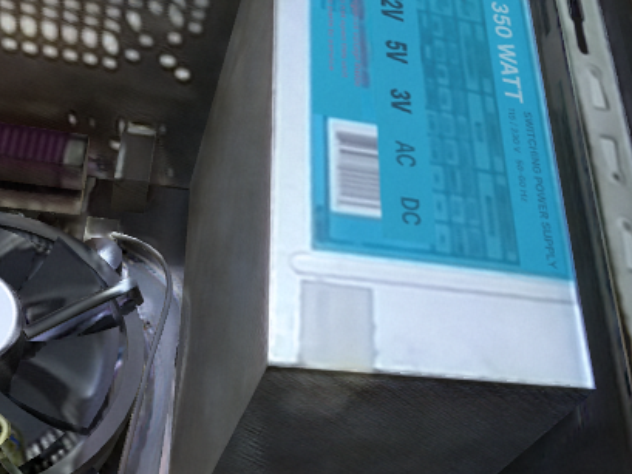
Estimate the distance from the camera to pixel 427,291. Reply in plain English. Depth: 203 millimeters.
What distance separates pixel 334,144 from the camera? Reply in plain English. About 217 millimeters.
Please verify whether the lens is less than 300 millimeters from pixel 371,3. Yep
Distance, pixel 434,119 to pixel 334,144? Reply in plain English. roughly 28 millimeters
